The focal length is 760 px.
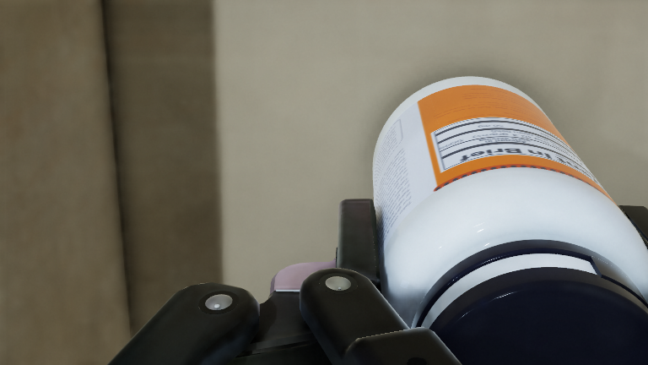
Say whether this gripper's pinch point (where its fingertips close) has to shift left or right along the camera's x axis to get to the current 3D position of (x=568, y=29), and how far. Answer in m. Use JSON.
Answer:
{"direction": "right", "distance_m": 0.029}

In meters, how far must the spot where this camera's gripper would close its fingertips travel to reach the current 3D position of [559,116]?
0.06

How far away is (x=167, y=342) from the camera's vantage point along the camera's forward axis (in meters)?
0.10

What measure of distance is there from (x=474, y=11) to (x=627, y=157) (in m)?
0.06

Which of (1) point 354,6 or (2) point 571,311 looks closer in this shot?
(2) point 571,311

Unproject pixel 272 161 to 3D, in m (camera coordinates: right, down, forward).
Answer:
(-0.015, -0.006, 0.220)

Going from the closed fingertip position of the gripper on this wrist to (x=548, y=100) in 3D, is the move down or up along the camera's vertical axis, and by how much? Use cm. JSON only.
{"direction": "up", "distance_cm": 3.4}

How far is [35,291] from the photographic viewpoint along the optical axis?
16.8cm

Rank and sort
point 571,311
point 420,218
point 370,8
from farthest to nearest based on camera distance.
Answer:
point 370,8
point 420,218
point 571,311

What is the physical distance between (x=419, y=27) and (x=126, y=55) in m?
0.08

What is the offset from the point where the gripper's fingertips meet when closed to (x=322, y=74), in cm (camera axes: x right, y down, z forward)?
(-3.6, -4.2, 4.1)

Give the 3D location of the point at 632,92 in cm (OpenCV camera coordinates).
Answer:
(8.5, -2.5, 20.8)

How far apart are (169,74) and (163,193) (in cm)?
3.6

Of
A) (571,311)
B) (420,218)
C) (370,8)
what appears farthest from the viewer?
(370,8)

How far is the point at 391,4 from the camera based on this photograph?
0.20 metres

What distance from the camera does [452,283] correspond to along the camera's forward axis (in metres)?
0.12

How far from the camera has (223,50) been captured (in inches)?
8.23

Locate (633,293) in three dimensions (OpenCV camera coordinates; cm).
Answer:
(4.5, 1.6, 11.1)

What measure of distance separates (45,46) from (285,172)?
0.255 feet

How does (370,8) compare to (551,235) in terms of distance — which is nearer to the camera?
(551,235)

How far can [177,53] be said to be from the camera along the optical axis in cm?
21.0

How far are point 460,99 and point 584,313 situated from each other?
8.2 centimetres

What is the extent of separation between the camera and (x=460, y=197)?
0.13m

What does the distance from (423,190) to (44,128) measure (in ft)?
0.28

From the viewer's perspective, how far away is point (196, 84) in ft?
0.70

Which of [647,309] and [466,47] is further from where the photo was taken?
[466,47]

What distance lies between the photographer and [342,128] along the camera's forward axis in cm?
21.5
